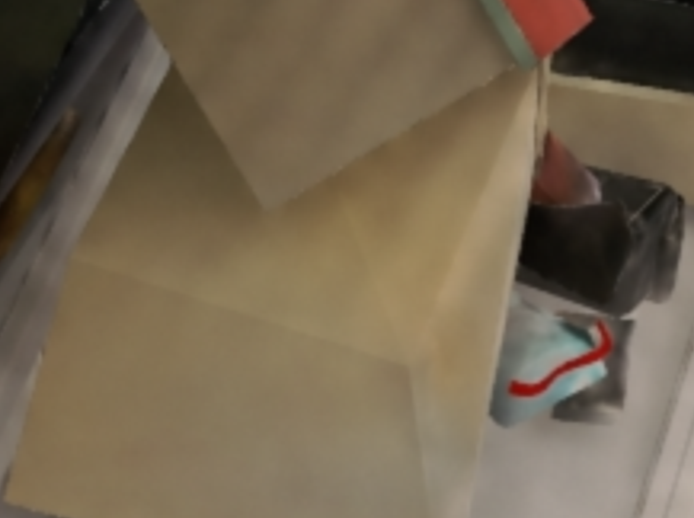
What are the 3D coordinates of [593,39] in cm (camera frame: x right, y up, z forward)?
(9.9, 8.8, 90.0)

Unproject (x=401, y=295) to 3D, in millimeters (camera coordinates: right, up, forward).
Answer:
(18, -12, 736)

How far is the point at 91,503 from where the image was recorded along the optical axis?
0.798 m

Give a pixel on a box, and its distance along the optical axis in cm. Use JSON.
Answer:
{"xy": [289, 295], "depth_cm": 74.9}

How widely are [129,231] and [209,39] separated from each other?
0.110 m

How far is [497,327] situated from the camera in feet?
2.486

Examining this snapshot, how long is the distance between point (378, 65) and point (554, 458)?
23.2 centimetres

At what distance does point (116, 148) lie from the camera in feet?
3.123

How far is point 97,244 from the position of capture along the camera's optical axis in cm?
78.2

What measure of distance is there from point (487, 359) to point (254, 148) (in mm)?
117

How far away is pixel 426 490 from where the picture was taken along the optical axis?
0.735m

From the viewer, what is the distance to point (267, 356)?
2.465 ft

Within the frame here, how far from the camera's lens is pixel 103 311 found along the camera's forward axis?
78.1 centimetres

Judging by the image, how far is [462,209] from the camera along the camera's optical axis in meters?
0.746
